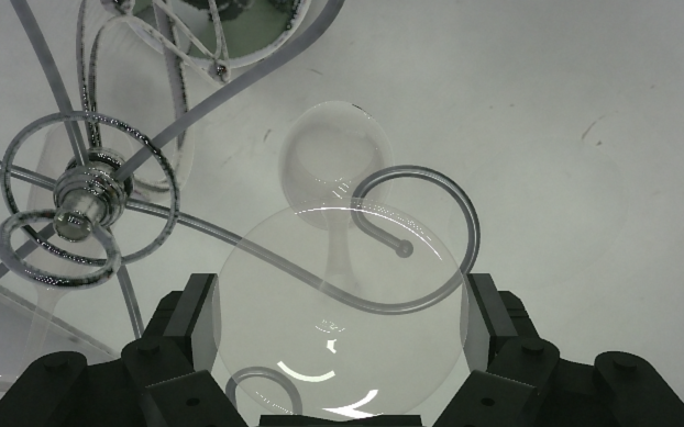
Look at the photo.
Relative to the camera, the wine glass rack at (206, 22) sits at a depth of 50 cm.
Of the spot at pixel (76, 168) and the clear wine glass at (389, 334), the camera is farther from the spot at pixel (76, 168).
Measured in 3D, the distance from the spot at pixel (519, 352) to the wine glass rack at (206, 22) is 41 cm.
The photo places the spot at pixel (418, 11) at a depth of 52 cm.
